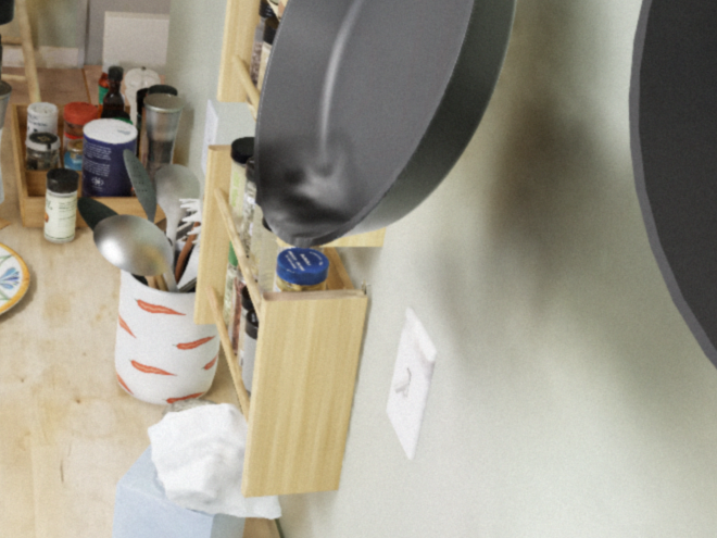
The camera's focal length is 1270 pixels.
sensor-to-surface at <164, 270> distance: 1478 mm
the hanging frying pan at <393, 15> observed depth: 867 mm
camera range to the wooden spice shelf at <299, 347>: 1187 mm
